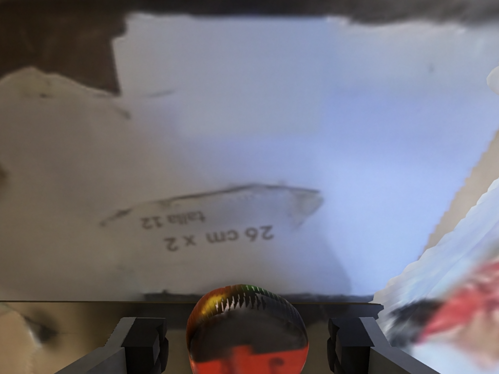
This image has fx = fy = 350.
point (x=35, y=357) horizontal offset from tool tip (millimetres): 84 left
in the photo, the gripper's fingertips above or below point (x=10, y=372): above
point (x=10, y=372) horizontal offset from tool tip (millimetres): 96 left
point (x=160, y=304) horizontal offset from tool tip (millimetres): 32 left
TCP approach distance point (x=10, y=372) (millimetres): 13
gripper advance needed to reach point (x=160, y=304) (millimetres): 6
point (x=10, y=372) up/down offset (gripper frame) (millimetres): 28 down
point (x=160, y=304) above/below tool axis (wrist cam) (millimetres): 7 up
